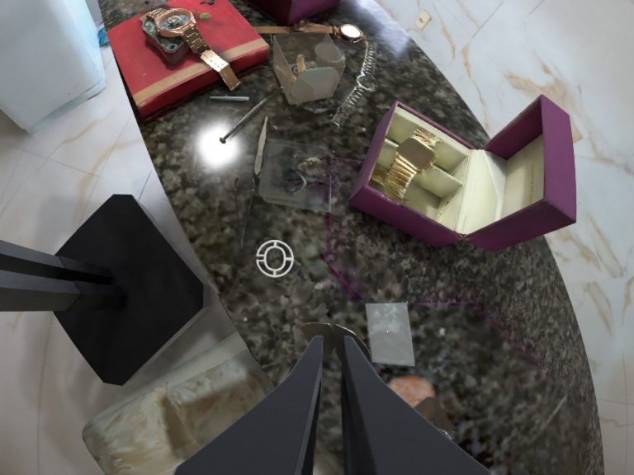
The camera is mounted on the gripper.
How much distance separates the camera from the rose gold link watch at pixel (183, 21)? I need it in cm. A rough figure will do. Say it as you would aloud.

Twenty-five centimetres

What is the depth value of the surface at (417, 88)? I need it in cm. A rough figure will do. Say it as you would aloud.

Thirty-five centimetres

In this image, which is closer: the surface at (551, 413) or the gold square watch at pixel (418, 160)?

The gold square watch at pixel (418, 160)

If you measured straight from the small translucent bag at pixel (397, 326) to the gold square watch at pixel (418, 160) with a ruler, what would you get? I need it in cm. A rough figure will do. Say it as you would aloud.

Sixteen centimetres

How far away does the small translucent bag at pixel (397, 326) sit from the point where this was shot? I need it in cm. A rough figure will do. Say it as you would aloud.

Twenty-eight centimetres

Checking: how far is the clear plastic case at pixel (318, 86) from my camera right now? I need it in cm. A rough figure will do. Say it as you would aloud.

Twenty-nine centimetres

If I'm looking through this camera, how far away is the surface at (300, 119)? I need it in cm. A rough figure will do. Say it as you would aloud.

Thirty-one centimetres

